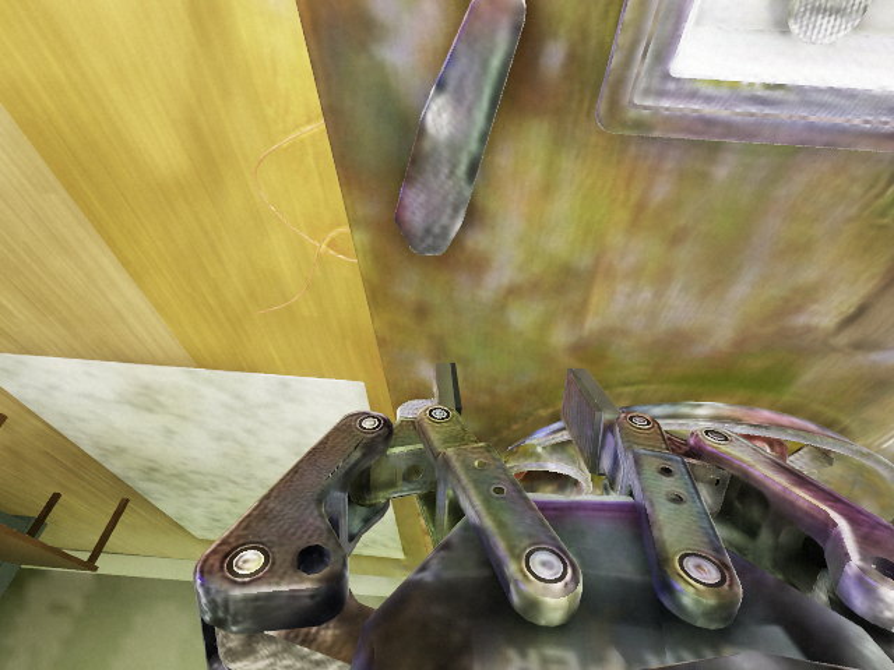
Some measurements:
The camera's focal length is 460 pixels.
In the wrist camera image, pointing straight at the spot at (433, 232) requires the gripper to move up.
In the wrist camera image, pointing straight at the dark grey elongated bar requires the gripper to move up.
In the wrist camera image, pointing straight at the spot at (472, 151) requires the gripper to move up.
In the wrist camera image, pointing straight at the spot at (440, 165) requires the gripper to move up.
